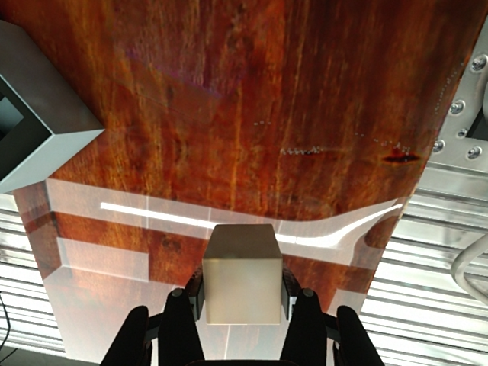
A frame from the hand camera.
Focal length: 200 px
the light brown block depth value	14 cm
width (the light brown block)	6 cm
